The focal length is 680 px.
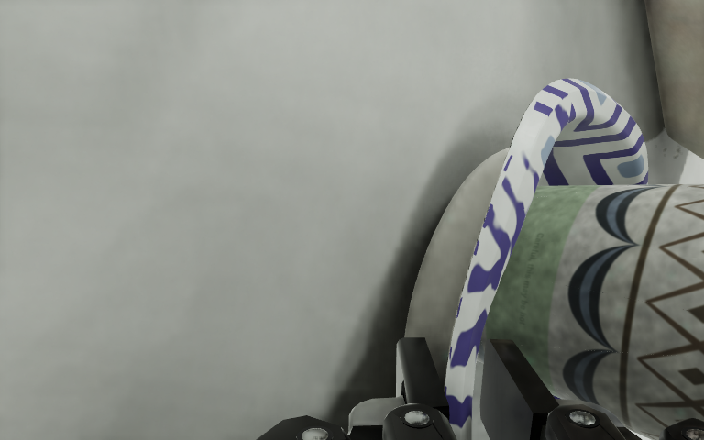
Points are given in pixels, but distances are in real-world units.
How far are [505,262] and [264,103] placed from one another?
0.065 meters

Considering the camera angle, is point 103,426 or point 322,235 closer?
point 103,426

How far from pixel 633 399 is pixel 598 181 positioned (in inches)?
3.70

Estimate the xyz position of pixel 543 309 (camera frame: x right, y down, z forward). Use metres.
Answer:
(0.049, 0.023, 0.174)

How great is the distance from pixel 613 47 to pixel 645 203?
0.146m

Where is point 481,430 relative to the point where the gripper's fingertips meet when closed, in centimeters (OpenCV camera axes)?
(2.1, 3.5, 6.7)

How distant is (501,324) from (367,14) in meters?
0.089

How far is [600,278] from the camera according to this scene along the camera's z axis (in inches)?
6.47

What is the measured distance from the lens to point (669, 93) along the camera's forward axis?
347 millimetres

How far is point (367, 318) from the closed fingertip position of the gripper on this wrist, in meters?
0.025

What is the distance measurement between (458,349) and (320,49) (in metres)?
0.070

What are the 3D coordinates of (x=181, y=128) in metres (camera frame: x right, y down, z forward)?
(-0.030, -0.016, 0.117)

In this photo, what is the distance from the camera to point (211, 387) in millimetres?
132

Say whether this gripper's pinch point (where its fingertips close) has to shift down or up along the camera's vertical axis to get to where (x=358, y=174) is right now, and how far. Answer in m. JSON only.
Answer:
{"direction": "up", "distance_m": 0.049}

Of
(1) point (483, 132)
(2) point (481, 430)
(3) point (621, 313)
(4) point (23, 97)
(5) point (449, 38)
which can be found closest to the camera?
(4) point (23, 97)

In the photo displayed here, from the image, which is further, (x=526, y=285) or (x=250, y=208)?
(x=526, y=285)

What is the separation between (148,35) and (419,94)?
83 mm

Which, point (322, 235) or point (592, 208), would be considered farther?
point (592, 208)

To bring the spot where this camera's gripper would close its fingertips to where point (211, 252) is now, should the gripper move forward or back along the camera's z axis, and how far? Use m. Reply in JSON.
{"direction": "back", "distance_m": 0.040}

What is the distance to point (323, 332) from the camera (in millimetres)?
158

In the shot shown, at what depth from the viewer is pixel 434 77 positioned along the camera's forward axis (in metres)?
0.181

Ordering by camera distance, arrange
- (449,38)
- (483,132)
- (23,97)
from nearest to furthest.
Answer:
(23,97)
(449,38)
(483,132)

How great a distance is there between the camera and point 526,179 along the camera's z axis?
0.504 ft

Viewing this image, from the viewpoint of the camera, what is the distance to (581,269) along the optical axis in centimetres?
16.8

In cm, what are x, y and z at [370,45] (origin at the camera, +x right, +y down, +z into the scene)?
(0.4, -4.0, 15.6)

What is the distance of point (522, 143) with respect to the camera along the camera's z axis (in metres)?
0.155

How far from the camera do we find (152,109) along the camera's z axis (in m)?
0.112
